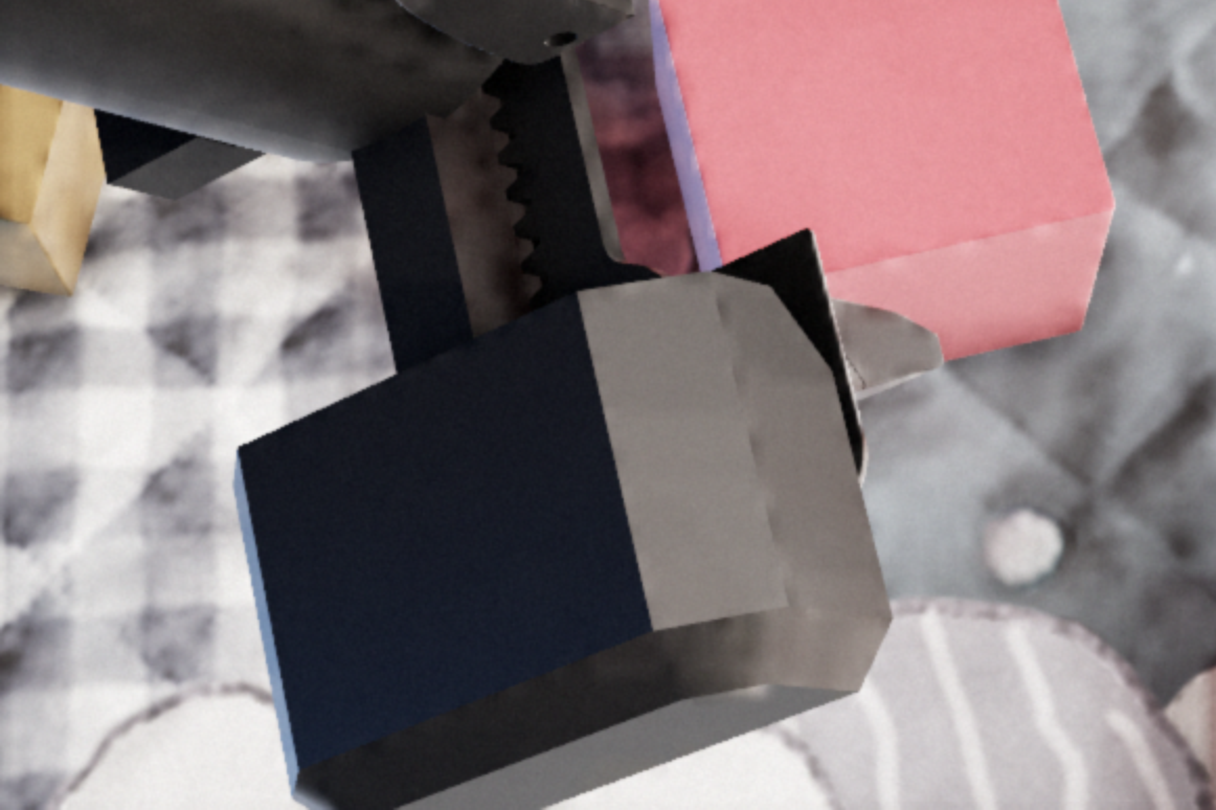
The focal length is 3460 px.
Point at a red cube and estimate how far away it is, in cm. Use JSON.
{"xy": [823, 45], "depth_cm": 43.9}
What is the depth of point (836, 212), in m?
0.43
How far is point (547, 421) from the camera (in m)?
0.32
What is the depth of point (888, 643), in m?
0.46
